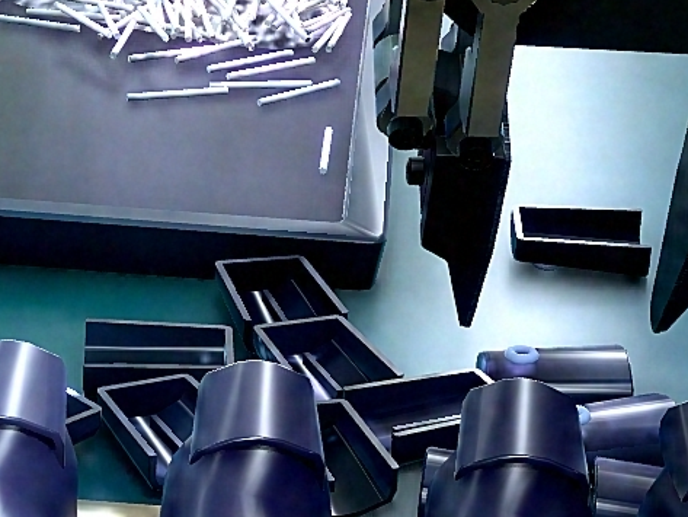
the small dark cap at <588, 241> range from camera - 64.8 cm
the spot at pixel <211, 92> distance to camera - 71.5 cm
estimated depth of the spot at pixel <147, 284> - 62.3 cm
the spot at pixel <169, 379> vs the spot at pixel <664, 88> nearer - the spot at pixel <169, 379>
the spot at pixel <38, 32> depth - 74.8 cm
